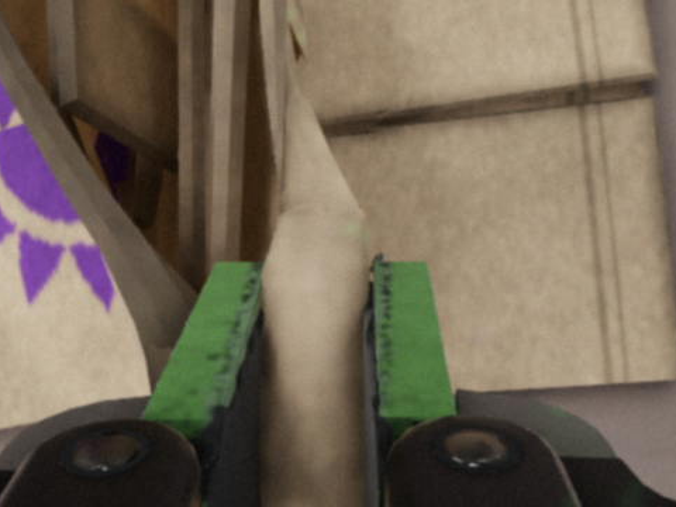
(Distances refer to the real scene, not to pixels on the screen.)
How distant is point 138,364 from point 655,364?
13.5cm

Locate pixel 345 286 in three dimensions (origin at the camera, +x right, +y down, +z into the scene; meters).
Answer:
(0.001, 0.003, 0.091)

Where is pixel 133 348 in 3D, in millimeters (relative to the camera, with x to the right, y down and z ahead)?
(-54, 25, 237)

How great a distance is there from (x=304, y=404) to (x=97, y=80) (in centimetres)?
6.6

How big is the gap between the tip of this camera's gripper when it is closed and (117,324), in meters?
0.145

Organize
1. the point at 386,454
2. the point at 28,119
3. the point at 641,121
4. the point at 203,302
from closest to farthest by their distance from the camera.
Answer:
1. the point at 386,454
2. the point at 203,302
3. the point at 28,119
4. the point at 641,121

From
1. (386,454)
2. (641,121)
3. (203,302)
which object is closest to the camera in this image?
(386,454)

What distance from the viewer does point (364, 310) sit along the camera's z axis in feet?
0.297

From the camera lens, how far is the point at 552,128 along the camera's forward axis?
23.8 cm

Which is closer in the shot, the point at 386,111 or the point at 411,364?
the point at 411,364

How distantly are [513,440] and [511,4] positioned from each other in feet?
0.668

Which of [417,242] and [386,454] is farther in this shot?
[417,242]

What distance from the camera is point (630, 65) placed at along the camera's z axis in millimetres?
235

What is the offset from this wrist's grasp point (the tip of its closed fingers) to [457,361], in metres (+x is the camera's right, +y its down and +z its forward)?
(0.034, 0.017, 0.133)

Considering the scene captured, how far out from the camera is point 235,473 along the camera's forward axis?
0.237 feet

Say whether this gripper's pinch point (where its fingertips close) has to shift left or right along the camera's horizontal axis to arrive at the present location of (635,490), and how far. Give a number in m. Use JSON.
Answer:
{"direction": "right", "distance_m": 0.023}

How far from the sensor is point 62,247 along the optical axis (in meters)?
0.242

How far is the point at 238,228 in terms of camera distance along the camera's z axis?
124mm

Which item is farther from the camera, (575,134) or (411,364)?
(575,134)

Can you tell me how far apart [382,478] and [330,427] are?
0.025 metres

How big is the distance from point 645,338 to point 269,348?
16.5 centimetres

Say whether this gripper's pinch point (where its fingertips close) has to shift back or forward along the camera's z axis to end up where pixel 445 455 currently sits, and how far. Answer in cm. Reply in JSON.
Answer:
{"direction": "back", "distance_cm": 4.6}

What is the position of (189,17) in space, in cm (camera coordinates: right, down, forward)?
(-2.4, -3.8, 14.5)

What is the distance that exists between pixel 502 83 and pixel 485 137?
15 mm

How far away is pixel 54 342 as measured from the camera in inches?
9.61

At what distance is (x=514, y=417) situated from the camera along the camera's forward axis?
7.4 cm

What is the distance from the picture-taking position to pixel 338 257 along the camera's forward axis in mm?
93
